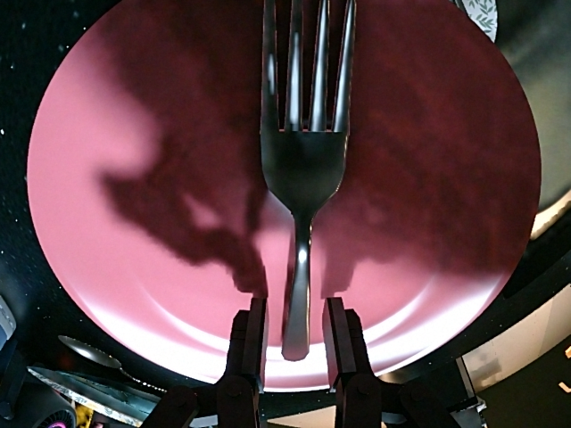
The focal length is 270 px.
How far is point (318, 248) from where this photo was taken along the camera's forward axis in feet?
0.359

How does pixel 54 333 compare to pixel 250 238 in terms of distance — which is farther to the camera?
pixel 54 333

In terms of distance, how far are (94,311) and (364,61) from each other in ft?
0.541

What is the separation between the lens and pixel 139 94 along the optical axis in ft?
0.216

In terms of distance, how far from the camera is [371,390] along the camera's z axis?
7.4 centimetres

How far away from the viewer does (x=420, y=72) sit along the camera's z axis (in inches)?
2.45

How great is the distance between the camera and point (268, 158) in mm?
79

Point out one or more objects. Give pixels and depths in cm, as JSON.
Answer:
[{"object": "silver spoon", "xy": [88, 350], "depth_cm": 18.8}, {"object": "metal fork", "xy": [285, 157], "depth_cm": 7.9}, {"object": "floral dish", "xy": [128, 415], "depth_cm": 18.7}]

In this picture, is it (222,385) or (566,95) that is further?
(566,95)

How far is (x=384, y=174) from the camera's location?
90mm

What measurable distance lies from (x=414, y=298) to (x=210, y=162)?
120 mm

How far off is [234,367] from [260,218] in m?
0.057

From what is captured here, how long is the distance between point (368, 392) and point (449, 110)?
0.093m

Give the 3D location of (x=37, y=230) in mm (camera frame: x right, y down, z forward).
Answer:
(-104, 7, 81)

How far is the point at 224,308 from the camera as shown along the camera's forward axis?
0.134 m

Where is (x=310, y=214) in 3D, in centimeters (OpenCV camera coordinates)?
(0.8, 0.0, 8.4)

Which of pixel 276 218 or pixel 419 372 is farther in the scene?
pixel 419 372

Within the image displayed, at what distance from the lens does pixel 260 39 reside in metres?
0.059
